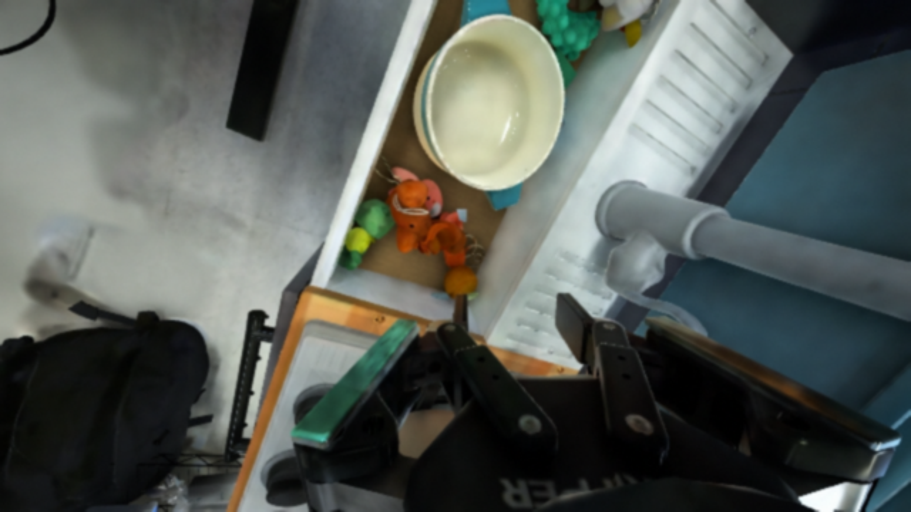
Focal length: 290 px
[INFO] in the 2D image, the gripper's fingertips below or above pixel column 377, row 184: below
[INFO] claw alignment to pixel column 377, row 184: left: 10.8 cm / up: 6.6 cm
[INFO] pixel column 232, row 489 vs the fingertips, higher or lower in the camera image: lower
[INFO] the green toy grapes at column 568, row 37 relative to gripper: right: 6.5 cm / up: 19.0 cm / forward: 13.5 cm
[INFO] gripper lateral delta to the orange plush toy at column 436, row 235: left: 5.0 cm
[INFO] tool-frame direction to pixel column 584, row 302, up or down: down
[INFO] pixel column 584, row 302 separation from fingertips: 14.1 cm
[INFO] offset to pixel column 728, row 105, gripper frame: right: 18.9 cm / up: 12.9 cm / forward: 10.2 cm
